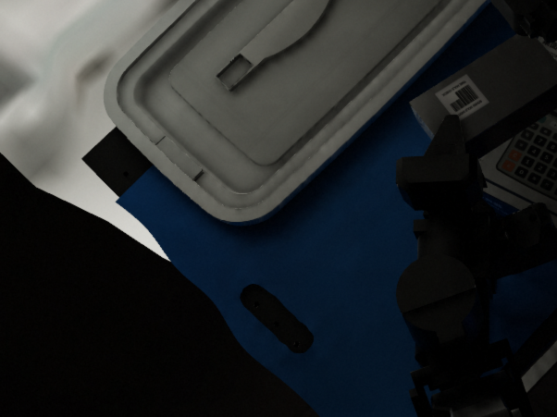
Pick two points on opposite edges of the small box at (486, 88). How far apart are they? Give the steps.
True size: about 7.1 cm
Edge pixels: (471, 63), (516, 134)
Apparent size = sqrt((516 - 471)^2 + (134 - 63)^2) = 84 px
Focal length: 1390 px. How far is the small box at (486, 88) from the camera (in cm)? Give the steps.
Distance from the camera = focal length * true size / apparent size = 1390 * 7.1 / 84 = 117.5 cm
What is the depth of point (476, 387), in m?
1.016
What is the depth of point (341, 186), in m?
1.286
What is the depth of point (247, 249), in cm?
127.7
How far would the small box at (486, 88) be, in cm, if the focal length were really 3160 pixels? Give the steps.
Distance from the camera = focal length * true size / apparent size = 3160 * 7.1 / 84 = 267.1 cm
